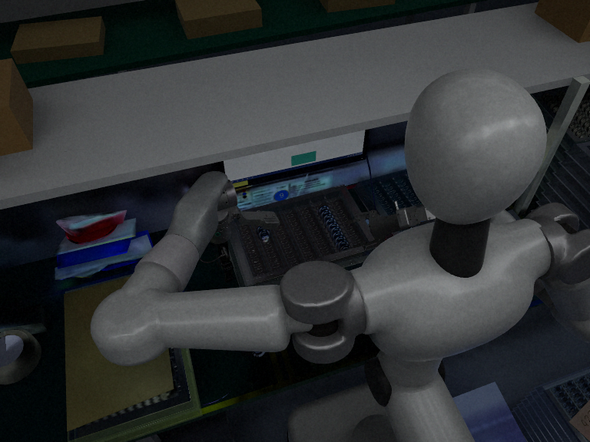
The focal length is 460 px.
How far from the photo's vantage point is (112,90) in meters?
1.046

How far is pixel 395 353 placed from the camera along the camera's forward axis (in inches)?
28.93

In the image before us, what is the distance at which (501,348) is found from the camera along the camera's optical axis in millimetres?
1978

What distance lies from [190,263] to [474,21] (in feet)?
3.357

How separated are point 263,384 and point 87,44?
1773 mm

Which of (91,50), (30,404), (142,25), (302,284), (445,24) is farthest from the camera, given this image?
(142,25)

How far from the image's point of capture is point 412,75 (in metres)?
1.084

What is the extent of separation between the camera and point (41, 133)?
94.4cm

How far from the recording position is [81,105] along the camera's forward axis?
100.7 centimetres

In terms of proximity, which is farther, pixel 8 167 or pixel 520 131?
pixel 8 167

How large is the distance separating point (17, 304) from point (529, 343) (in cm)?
194.8

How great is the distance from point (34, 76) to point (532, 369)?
2480mm

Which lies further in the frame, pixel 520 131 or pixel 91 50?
pixel 91 50

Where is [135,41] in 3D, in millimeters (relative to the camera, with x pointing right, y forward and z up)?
(-770, 2223, 867)

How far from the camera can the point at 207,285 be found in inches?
51.43

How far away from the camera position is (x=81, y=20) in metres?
2.234

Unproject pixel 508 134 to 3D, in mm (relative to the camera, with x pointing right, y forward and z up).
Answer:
(233, 500, 94)
